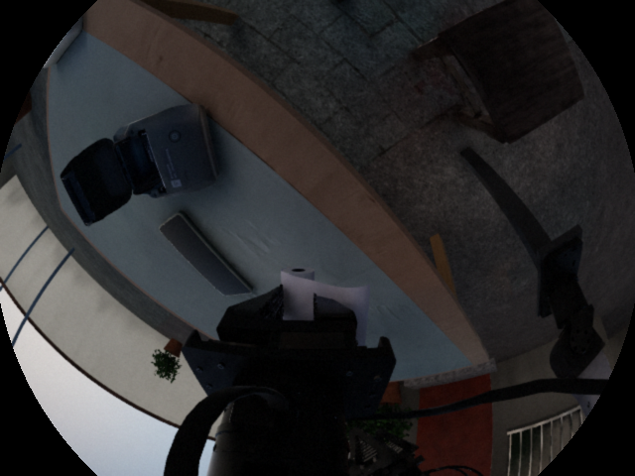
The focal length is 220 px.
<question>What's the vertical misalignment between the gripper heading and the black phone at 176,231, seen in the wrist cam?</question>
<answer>Up by 2.2 centimetres</answer>
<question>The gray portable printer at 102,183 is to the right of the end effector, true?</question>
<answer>No</answer>
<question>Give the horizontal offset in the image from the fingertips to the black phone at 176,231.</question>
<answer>Left by 18.7 centimetres</answer>
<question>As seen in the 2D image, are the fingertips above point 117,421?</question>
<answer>Yes</answer>
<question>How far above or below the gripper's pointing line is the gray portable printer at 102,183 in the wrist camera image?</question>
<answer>Up by 11.0 centimetres</answer>
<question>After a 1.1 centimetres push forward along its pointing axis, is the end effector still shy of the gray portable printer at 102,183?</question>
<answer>Yes</answer>
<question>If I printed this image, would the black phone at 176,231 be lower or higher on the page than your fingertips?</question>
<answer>Higher</answer>
